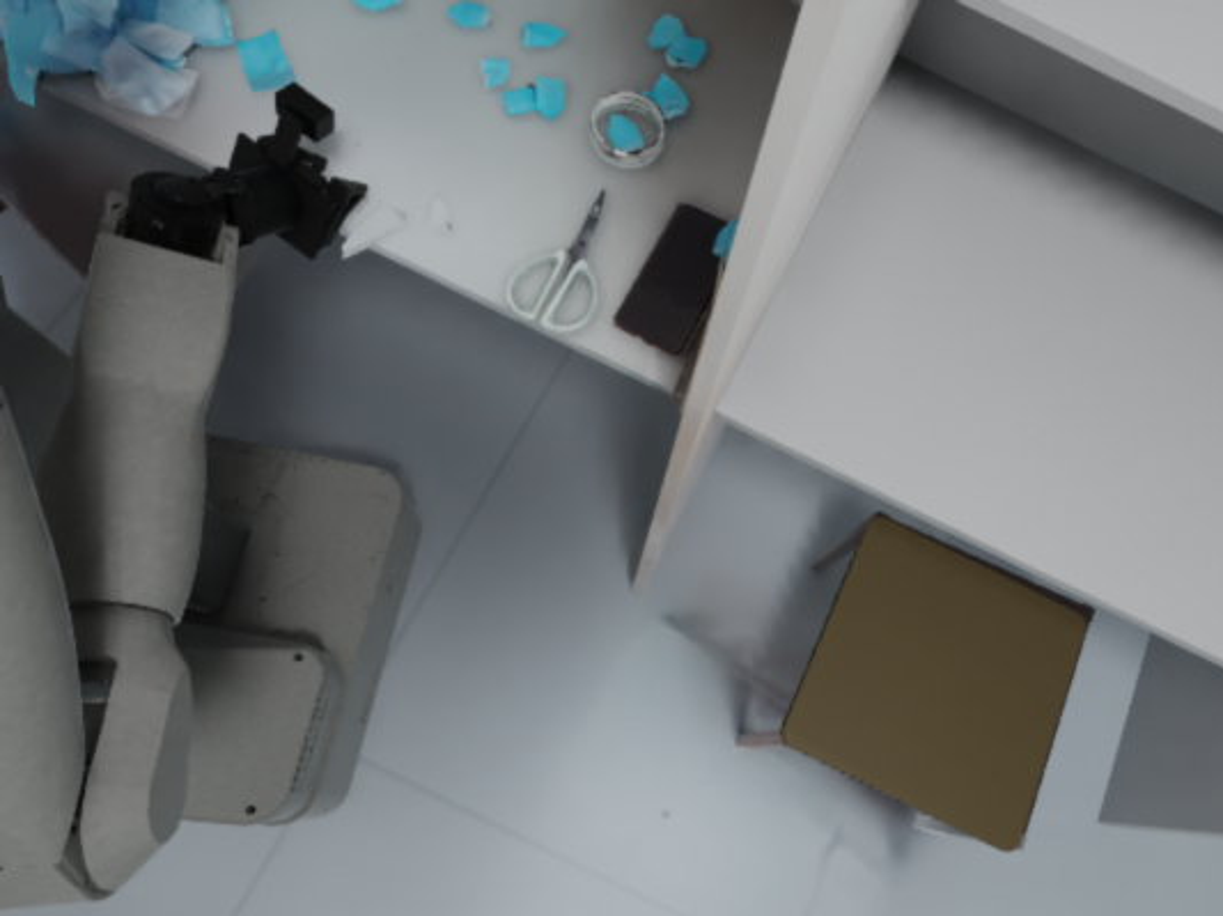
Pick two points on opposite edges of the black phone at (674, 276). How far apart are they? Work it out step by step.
Real span: about 8.1 cm
Edges: (647, 261), (713, 297)
Apparent span = sqrt((713 - 647)^2 + (297 - 261)^2) = 75 px
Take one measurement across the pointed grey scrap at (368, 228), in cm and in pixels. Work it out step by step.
Real span: about 6.5 cm
Edges: (344, 243), (398, 211)
Apparent span = sqrt((398 - 344)^2 + (243 - 211)^2) = 63 px
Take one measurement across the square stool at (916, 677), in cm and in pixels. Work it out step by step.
Real span: about 35.8 cm
Edges: (819, 635), (1055, 737)
Apparent span = sqrt((1055 - 819)^2 + (737 - 635)^2) = 257 px
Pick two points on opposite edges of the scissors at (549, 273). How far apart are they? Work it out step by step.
Real span: about 7.8 cm
Edges: (513, 273), (589, 273)
Apparent span = 589 - 513 = 76 px
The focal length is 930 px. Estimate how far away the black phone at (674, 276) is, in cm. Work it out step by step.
Depth = focal length * real span / apparent span = 930 * 8.1 / 75 = 100.4 cm
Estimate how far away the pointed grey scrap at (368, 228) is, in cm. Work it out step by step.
Depth = focal length * real span / apparent span = 930 * 6.5 / 63 = 96.0 cm
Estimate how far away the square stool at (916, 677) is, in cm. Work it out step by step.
Depth = focal length * real span / apparent span = 930 * 35.8 / 257 = 129.5 cm
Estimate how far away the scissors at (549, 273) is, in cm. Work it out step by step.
Depth = focal length * real span / apparent span = 930 * 7.8 / 76 = 95.4 cm
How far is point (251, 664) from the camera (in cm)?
112.5
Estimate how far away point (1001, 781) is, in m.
1.259
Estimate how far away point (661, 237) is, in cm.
100.9
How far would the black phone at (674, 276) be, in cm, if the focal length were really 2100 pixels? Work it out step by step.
Depth = focal length * real span / apparent span = 2100 * 8.1 / 75 = 226.8 cm
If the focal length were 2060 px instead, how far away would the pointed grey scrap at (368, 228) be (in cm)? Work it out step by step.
Depth = focal length * real span / apparent span = 2060 * 6.5 / 63 = 212.5 cm
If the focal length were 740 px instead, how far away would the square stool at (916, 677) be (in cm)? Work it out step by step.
Depth = focal length * real span / apparent span = 740 * 35.8 / 257 = 103.1 cm
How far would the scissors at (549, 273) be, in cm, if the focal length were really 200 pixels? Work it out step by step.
Depth = focal length * real span / apparent span = 200 * 7.8 / 76 = 20.5 cm
